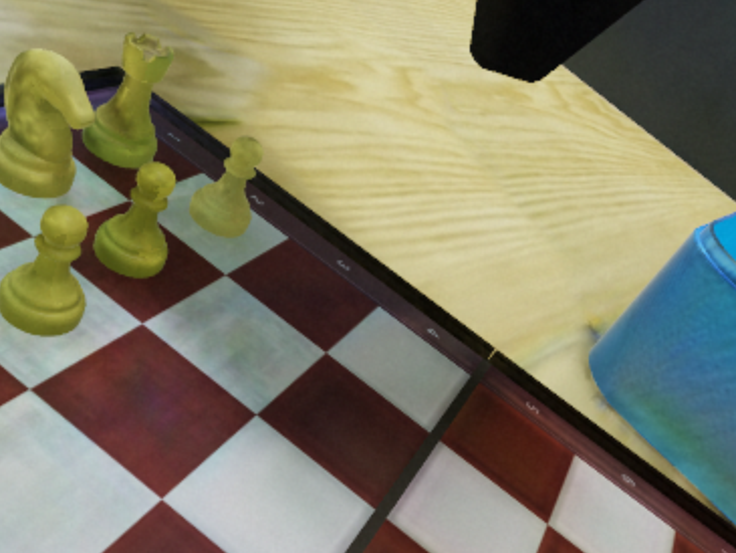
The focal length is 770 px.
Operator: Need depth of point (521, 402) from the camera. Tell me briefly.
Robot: Roughly 0.169 meters from the viewpoint.
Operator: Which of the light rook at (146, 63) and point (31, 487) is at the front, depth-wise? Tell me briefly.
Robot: The nearer one is point (31, 487).
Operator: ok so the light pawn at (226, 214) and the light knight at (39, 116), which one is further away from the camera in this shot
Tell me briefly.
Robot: The farther one is the light pawn.
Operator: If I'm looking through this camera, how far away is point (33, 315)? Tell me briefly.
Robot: Depth: 0.116 meters.
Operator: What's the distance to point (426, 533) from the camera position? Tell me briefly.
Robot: Depth: 0.125 meters.
